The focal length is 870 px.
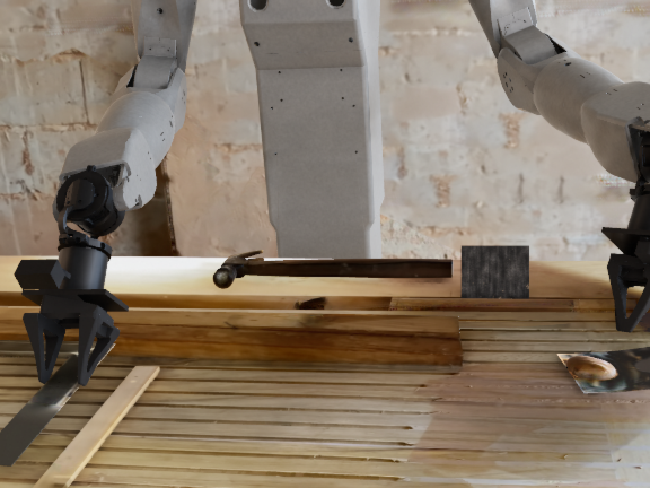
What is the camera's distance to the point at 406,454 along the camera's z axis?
2.777 feet

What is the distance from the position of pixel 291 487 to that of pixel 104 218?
1.369 ft

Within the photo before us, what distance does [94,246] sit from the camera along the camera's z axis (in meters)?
1.022

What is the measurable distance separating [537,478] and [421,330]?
0.298m

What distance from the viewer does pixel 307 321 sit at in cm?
110.1

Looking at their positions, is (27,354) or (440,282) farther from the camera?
(440,282)

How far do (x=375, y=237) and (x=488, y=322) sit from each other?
456 mm

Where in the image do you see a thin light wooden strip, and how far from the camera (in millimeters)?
[79,445], 892 millimeters

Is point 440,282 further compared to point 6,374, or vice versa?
point 440,282

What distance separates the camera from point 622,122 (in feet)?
3.374

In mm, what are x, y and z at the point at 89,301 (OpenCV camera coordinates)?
(-271, 66, 1010)

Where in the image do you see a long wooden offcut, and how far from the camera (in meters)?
(395,301), 1.197 meters

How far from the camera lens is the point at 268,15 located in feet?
4.336

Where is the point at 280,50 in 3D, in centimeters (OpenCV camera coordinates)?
(-7.0, -30.5, 137.0)

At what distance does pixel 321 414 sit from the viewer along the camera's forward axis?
932 mm

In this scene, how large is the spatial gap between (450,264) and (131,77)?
60.2cm

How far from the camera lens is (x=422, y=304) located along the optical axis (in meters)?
1.179

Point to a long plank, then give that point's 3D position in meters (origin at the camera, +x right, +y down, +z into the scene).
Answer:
(216,328), at (-0.137, 0.106, 1.100)

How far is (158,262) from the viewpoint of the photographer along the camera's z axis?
141.1 centimetres

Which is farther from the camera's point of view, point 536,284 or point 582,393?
point 536,284
